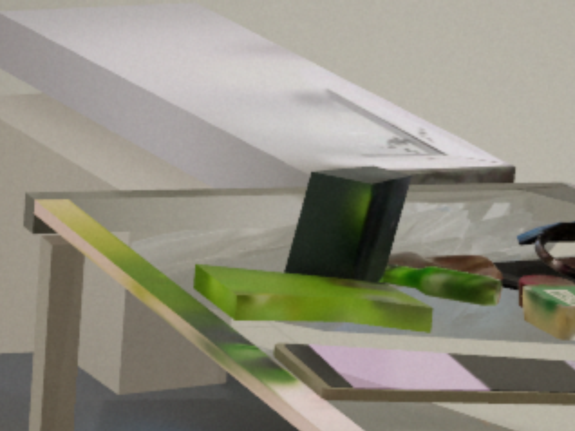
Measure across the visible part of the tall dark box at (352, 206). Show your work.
Physical span ≈ 9.0 cm
Endpoints: (333, 276), (363, 166)
Span in pixels = √((363 - 333)² + (276 - 166)²) = 114 px
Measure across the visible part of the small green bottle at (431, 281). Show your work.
Physical span ≈ 9.6 cm
Endpoints: (385, 273), (500, 293)
Span in pixels = √((500 - 385)² + (293 - 273)²) = 117 px
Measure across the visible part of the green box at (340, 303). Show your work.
Physical span ≈ 19.3 cm
Endpoints: (193, 289), (432, 313)
Span in pixels = √((432 - 193)² + (313 - 289)²) = 240 px
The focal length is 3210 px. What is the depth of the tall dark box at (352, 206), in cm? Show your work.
Depth = focal length × physical span / span in pixels = 3210 × 9.0 / 114 = 253.4 cm
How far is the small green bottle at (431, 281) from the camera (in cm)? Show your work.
Depth = focal length × physical span / span in pixels = 3210 × 9.6 / 117 = 263.4 cm
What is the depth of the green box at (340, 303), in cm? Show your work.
Depth = focal length × physical span / span in pixels = 3210 × 19.3 / 240 = 258.1 cm
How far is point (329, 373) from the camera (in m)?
2.298
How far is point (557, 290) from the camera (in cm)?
251.0
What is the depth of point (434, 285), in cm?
254.5
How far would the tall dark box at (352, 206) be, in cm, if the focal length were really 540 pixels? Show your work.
Depth = focal length × physical span / span in pixels = 540 × 9.0 / 114 = 42.6 cm
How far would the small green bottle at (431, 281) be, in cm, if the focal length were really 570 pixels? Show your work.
Depth = focal length × physical span / span in pixels = 570 × 9.6 / 117 = 46.8 cm
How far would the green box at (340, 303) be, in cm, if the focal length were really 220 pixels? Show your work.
Depth = focal length × physical span / span in pixels = 220 × 19.3 / 240 = 17.7 cm
